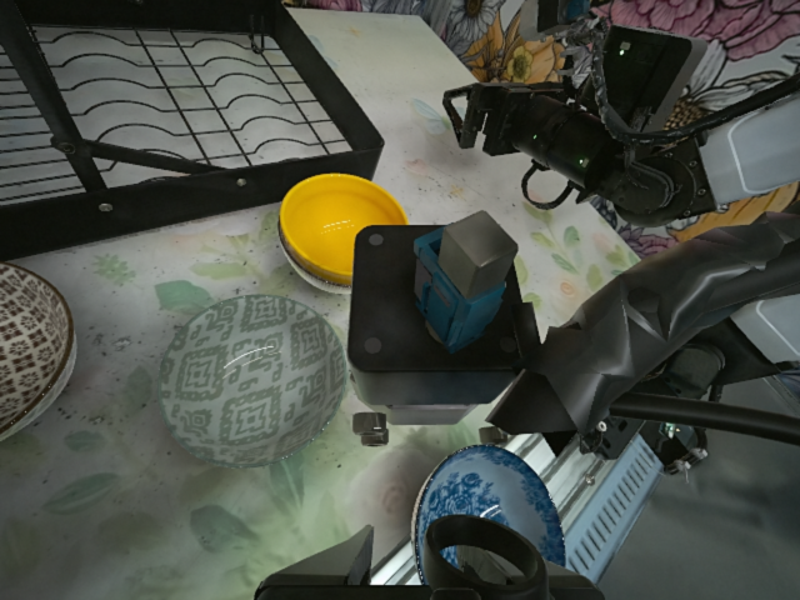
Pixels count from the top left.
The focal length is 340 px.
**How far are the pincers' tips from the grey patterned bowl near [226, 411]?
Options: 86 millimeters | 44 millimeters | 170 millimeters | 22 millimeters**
170 millimeters

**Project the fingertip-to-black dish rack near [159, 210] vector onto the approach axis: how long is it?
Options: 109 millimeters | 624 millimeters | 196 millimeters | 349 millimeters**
109 millimeters

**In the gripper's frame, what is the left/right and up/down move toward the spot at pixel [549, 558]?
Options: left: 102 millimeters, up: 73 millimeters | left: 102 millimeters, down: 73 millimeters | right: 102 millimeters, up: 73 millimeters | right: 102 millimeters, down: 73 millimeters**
right: 102 millimeters, down: 73 millimeters

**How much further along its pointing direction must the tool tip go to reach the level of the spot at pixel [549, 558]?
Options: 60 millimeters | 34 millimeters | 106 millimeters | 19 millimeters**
106 millimeters

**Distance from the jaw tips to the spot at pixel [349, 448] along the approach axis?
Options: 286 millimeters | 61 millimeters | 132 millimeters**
132 millimeters

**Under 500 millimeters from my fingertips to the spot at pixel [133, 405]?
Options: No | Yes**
Yes

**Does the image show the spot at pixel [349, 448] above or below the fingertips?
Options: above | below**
above

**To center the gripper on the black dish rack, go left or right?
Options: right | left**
left

